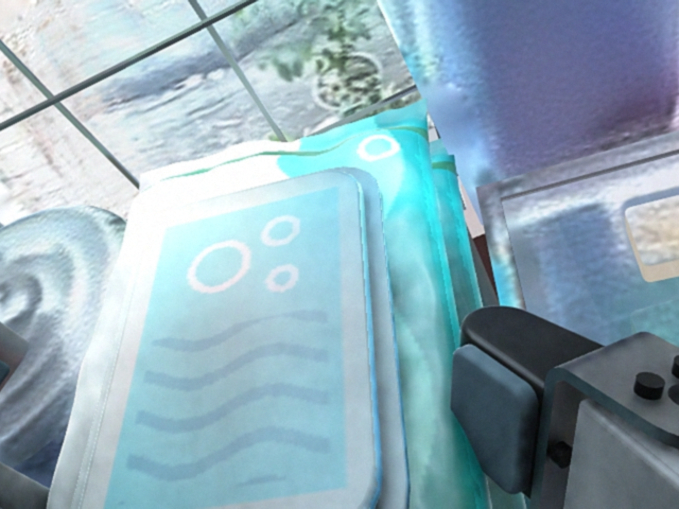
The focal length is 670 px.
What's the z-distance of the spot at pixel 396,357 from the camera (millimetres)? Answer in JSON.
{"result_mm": 130}

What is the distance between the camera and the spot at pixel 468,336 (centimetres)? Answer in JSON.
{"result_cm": 11.9}

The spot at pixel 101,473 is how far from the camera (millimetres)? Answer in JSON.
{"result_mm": 128}

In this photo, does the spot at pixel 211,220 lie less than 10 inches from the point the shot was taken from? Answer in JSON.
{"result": true}

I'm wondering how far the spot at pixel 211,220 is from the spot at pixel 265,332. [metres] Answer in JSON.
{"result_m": 0.042}

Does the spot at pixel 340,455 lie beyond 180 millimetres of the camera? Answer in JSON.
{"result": false}

